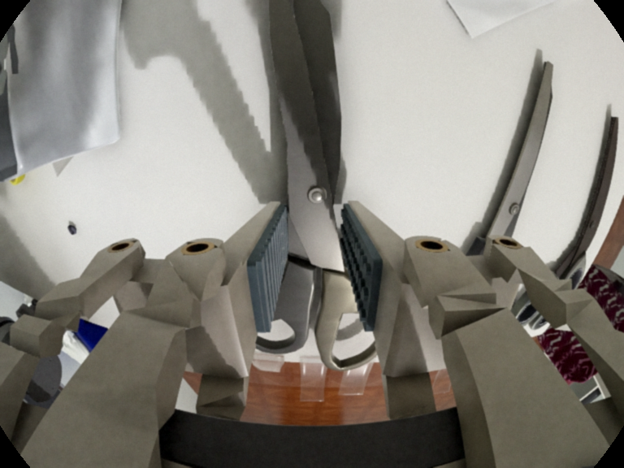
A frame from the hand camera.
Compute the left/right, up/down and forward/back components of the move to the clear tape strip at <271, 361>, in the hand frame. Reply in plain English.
To get to the clear tape strip at <271, 361>: 3 centimeters to the left, 13 centimeters down and 4 centimeters forward.
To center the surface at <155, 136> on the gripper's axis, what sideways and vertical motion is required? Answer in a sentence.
Move 7 centimeters to the left and 4 centimeters up to align with the surface at <155, 136>.
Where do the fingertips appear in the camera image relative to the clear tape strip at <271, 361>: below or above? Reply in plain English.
In the camera image, the fingertips are above the clear tape strip at <271, 361>.
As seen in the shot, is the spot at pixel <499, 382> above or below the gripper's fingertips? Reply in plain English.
The spot at pixel <499, 382> appears below the gripper's fingertips in the shot.
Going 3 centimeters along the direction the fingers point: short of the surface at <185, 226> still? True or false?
false
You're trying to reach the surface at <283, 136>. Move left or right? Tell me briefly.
Going by the photo, left.
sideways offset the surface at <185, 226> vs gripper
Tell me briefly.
Best guess: 7 centimeters to the left.
